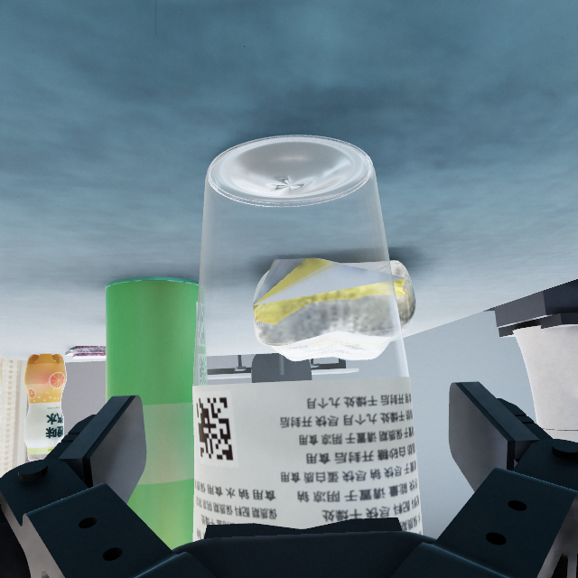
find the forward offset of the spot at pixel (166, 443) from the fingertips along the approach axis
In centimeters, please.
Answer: about 14.4cm
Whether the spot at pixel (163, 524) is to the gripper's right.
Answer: nope
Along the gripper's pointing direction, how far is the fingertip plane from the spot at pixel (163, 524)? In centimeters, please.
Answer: about 12.7cm
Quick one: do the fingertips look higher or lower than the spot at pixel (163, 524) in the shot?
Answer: higher
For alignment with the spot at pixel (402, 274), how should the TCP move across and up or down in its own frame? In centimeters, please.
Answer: right by 6.6cm, then up by 1.7cm
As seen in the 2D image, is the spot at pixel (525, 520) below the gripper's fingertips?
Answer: yep
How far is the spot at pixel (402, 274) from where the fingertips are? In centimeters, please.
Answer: about 17.3cm
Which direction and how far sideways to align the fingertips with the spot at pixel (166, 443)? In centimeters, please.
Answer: left by 7.4cm
